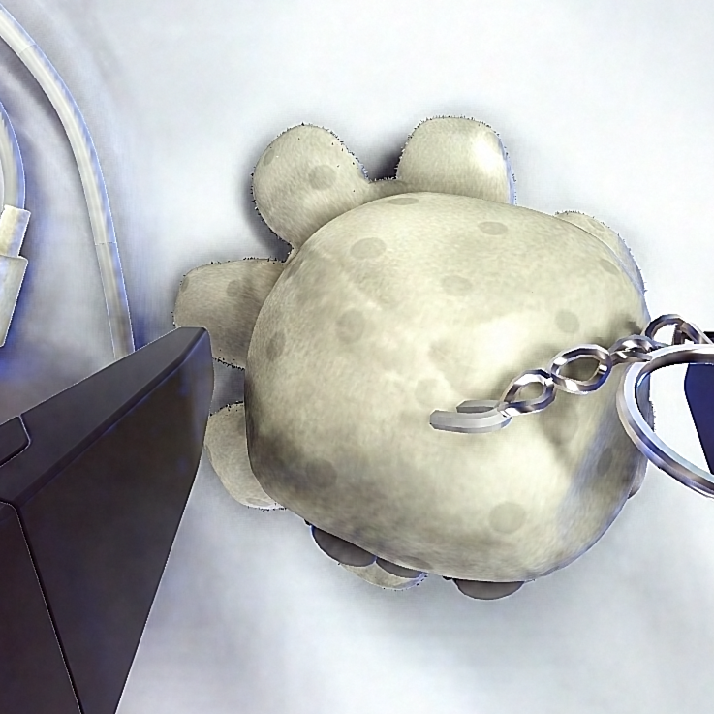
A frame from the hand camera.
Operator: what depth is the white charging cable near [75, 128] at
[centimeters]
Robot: 13.4cm
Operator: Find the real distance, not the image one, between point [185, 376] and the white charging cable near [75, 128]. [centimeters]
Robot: 6.4cm
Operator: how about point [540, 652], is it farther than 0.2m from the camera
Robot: nope
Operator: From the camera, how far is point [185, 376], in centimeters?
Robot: 9.7cm
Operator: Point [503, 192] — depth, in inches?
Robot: 4.9in
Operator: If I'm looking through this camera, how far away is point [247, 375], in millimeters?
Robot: 101mm
